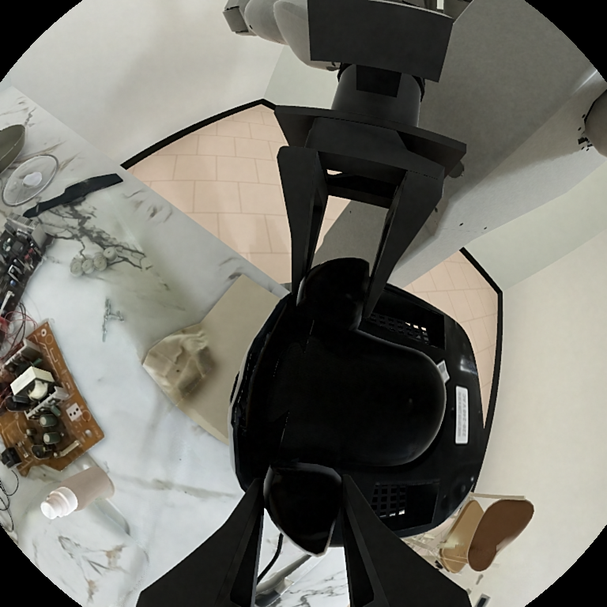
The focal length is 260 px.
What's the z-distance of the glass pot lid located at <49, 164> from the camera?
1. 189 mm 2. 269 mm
2
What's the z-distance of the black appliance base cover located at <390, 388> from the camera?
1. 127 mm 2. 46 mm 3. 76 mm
1
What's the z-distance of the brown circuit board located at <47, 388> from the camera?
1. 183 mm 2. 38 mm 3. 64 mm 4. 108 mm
1
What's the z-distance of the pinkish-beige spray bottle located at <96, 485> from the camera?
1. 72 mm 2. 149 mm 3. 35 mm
2
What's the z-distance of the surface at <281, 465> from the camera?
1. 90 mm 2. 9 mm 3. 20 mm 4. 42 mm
1
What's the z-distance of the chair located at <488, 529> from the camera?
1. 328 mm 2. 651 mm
2
